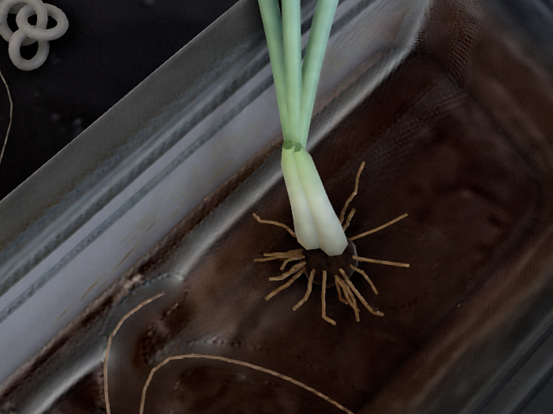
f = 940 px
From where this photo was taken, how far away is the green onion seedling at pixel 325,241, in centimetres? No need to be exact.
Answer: Around 29 cm.
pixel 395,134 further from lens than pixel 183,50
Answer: yes
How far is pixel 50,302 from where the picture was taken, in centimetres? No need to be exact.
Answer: Close to 26 cm.
